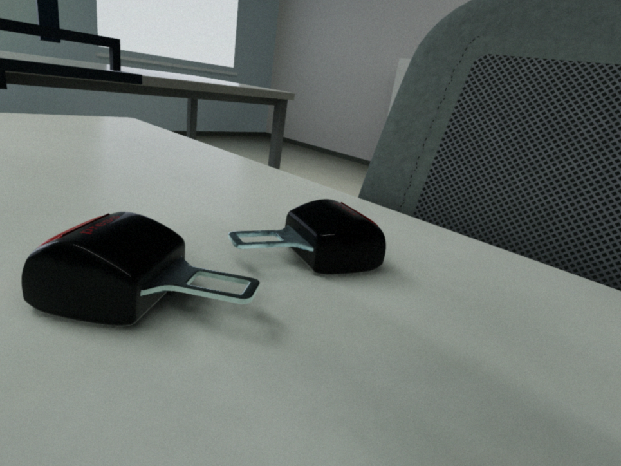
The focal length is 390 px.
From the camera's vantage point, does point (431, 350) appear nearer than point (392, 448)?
No

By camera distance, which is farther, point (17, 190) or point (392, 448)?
point (17, 190)

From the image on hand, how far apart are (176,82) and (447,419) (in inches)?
53.74

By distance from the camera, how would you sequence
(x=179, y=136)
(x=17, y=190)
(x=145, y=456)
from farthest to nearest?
(x=179, y=136) → (x=17, y=190) → (x=145, y=456)

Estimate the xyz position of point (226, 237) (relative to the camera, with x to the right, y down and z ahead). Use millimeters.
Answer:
(-54, 3, 251)

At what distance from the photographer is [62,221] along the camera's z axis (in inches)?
9.32

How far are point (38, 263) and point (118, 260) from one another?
0.097ft

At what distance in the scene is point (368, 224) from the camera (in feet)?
0.72

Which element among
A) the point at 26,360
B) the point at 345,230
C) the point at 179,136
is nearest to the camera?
the point at 26,360

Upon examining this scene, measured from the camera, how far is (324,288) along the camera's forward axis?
207mm

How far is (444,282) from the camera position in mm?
234

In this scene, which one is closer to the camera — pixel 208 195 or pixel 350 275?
pixel 350 275

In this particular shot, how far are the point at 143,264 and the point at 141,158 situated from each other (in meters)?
0.30

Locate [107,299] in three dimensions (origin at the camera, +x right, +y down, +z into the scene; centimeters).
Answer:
(-7.5, 2.5, 14.6)

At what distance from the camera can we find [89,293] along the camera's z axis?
0.476ft

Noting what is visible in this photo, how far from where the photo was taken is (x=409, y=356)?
163mm

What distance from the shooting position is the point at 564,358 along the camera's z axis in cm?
17.8

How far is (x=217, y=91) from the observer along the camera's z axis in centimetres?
140.3

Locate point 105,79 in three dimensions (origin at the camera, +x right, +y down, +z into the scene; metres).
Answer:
(-0.538, -0.404, 1.027)

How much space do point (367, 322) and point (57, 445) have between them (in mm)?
122

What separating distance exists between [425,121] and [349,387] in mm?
297

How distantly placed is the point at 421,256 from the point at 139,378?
193 millimetres

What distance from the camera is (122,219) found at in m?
0.17
